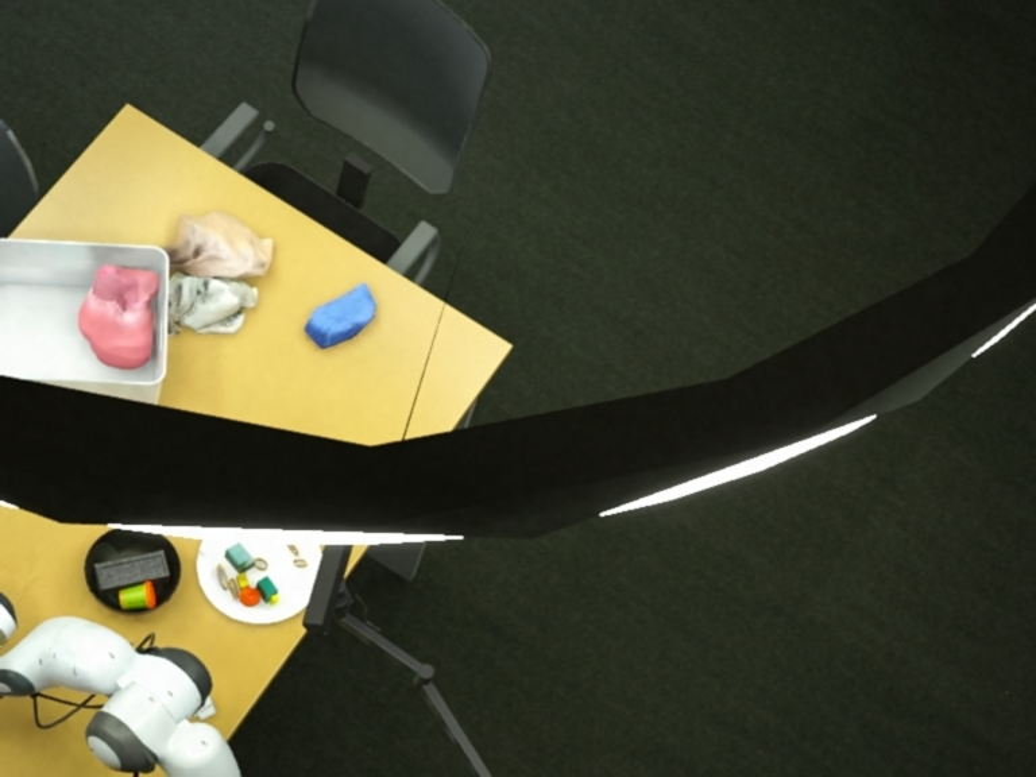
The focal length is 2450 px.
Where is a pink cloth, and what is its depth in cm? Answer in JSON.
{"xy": [126, 314], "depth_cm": 451.2}
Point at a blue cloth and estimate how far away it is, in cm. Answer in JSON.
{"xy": [341, 312], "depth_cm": 472.0}
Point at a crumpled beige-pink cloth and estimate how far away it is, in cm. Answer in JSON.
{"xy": [209, 239], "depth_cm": 466.2}
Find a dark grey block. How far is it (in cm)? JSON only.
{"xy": [128, 573], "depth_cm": 435.4}
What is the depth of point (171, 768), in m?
3.737
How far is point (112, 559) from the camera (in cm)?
440.9
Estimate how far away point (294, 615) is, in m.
4.433
